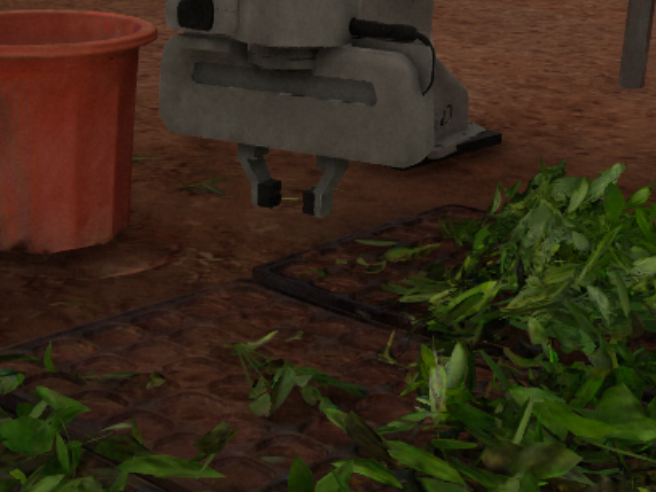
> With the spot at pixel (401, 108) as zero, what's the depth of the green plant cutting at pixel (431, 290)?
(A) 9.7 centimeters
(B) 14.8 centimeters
B
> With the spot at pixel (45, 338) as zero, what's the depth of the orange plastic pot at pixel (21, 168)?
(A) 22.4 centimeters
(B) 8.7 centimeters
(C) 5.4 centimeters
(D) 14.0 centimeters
A
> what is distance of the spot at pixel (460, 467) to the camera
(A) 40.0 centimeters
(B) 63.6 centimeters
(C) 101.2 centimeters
B
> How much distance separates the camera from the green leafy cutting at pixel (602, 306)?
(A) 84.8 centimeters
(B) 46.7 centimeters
A
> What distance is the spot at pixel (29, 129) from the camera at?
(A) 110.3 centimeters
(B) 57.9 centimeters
A
